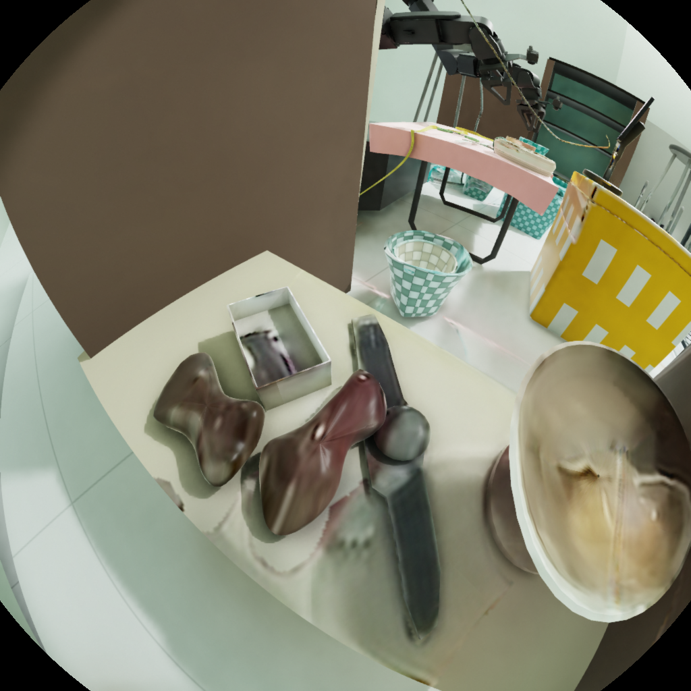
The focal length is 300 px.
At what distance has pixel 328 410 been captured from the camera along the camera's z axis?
0.17 m

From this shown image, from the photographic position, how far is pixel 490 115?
4.000 feet

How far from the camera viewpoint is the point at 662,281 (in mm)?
328

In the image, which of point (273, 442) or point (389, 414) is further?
point (389, 414)

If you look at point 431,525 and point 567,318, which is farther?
point 567,318

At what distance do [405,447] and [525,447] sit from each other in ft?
0.24

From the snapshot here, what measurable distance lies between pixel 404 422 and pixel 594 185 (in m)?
0.56

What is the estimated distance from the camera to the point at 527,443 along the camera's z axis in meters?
0.12

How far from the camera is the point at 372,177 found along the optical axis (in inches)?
28.33

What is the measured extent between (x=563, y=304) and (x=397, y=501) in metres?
0.61

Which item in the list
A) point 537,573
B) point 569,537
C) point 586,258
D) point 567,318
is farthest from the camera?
point 567,318

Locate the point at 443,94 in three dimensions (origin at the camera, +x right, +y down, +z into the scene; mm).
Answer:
(615, -1581, 1322)

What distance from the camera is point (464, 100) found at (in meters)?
1.26

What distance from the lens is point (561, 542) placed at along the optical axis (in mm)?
90

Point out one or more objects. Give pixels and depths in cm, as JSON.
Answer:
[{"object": "bowl", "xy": [625, 446], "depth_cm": 13.1}, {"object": "white box", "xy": [279, 330], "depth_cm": 22.1}]

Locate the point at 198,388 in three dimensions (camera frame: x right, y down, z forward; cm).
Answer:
(-9.2, 2.7, 16.8)

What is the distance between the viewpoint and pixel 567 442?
5.30 inches

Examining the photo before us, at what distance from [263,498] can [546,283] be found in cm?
66.6
